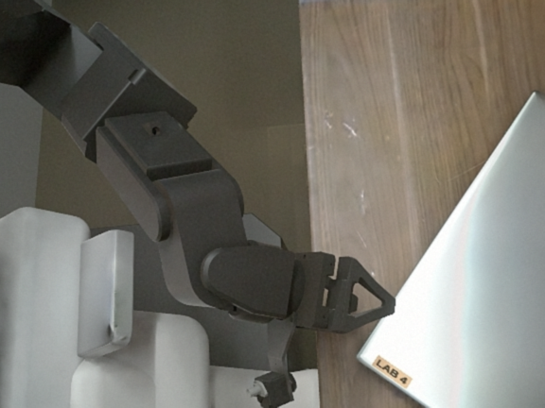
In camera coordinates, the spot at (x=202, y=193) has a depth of 0.525 meters.
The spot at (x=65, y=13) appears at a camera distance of 1.981 meters.
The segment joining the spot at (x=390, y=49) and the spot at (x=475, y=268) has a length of 0.293 meters.
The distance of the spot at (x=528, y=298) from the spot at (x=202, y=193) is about 0.354 meters.
